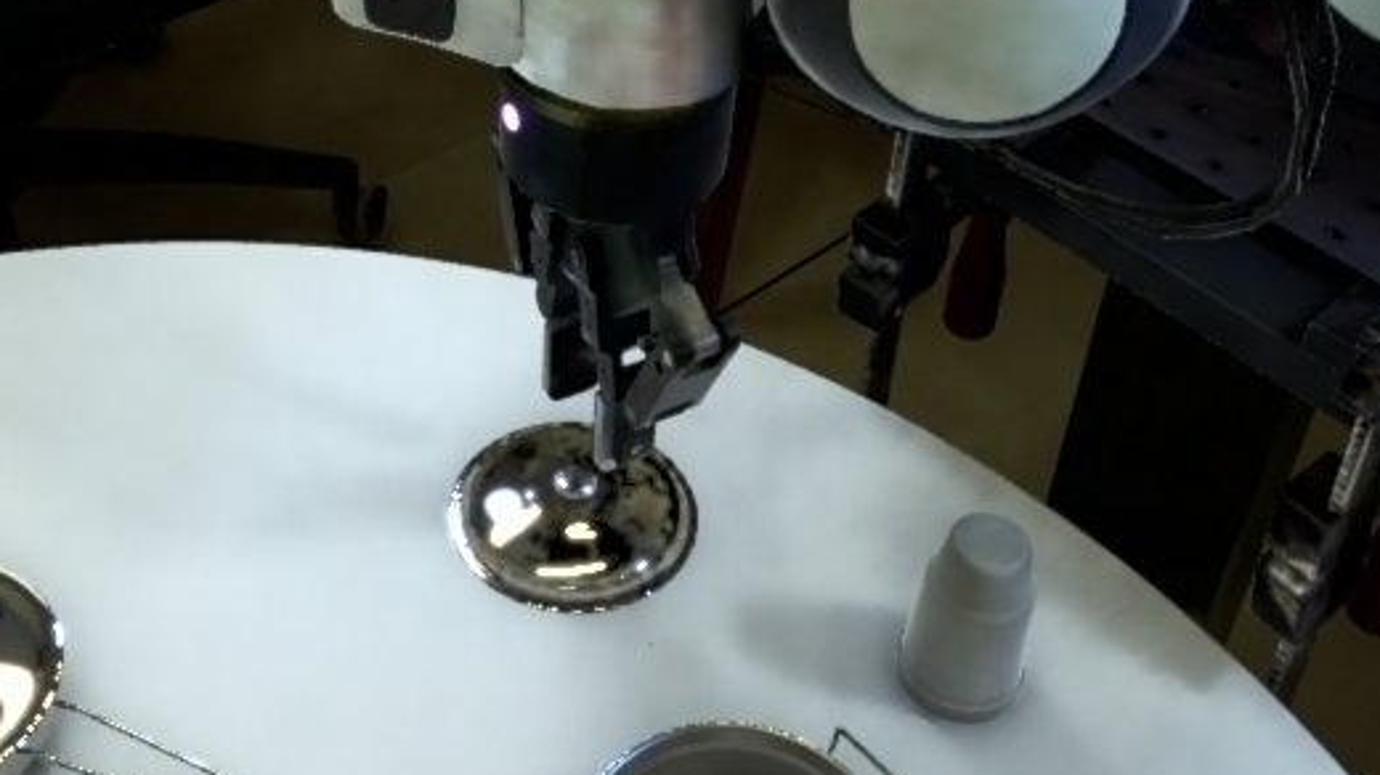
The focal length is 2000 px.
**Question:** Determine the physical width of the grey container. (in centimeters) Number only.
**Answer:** 4.0

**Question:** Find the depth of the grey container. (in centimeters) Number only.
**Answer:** 68.3

